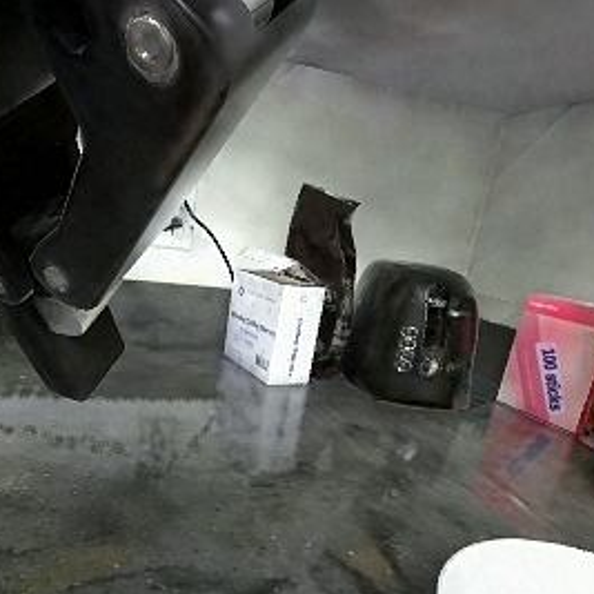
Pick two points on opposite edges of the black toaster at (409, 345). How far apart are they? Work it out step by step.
Actual size ≈ 20.8 cm
Endpoints: (402, 404), (421, 262)
Size in pixels = √((421 - 402)² + (404 - 262)²) = 143 px
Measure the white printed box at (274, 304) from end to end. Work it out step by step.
Actual size ≈ 17.6 cm
Endpoints: (259, 377), (285, 256)
Size in pixels = √((285 - 259)² + (377 - 256)²) = 124 px
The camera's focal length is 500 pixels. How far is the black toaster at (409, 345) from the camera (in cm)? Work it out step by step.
Depth = focal length × actual size / size in pixels = 500 × 20.8 / 143 = 72.7 cm
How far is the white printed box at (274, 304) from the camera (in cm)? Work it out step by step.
Depth = focal length × actual size / size in pixels = 500 × 17.6 / 124 = 71.0 cm
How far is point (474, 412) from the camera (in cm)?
70.6
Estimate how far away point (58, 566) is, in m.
0.31
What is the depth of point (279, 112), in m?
0.80
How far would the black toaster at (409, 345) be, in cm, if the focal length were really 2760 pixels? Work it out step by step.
Depth = focal length × actual size / size in pixels = 2760 × 20.8 / 143 = 401.5 cm
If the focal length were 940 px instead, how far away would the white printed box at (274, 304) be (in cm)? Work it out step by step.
Depth = focal length × actual size / size in pixels = 940 × 17.6 / 124 = 133.4 cm
